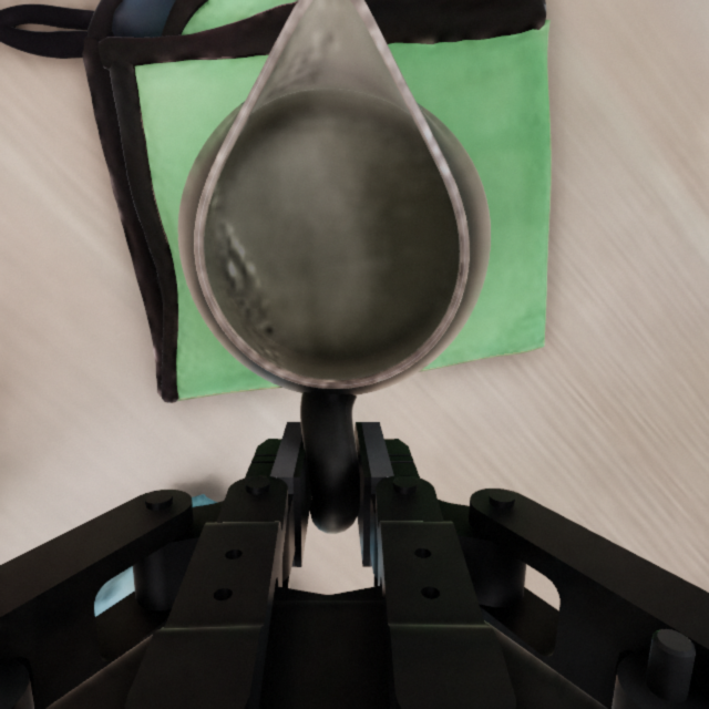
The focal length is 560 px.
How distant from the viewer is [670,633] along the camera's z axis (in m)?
0.07

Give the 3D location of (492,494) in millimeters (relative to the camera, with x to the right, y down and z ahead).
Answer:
(27, 27, 108)

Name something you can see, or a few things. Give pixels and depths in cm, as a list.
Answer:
- pitcher (290, 263): 18.5 cm

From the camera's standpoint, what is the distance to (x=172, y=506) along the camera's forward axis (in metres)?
0.10

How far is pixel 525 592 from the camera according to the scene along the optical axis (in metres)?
0.11

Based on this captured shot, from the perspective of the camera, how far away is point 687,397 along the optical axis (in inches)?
9.90

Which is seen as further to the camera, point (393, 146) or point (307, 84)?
point (393, 146)

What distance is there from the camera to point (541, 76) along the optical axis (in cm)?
20.7

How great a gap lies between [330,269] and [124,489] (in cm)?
14.4

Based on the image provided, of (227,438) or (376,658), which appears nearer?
(376,658)

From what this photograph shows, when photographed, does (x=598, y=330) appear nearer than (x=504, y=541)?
No

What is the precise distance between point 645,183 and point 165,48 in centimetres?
19.3

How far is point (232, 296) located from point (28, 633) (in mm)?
121

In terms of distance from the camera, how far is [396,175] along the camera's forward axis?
178 millimetres

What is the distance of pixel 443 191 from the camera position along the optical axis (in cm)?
17.9

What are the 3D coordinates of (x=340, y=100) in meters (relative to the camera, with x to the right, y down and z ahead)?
(-0.004, -0.076, 0.165)

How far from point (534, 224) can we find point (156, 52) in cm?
15.3

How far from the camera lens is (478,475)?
0.26 m
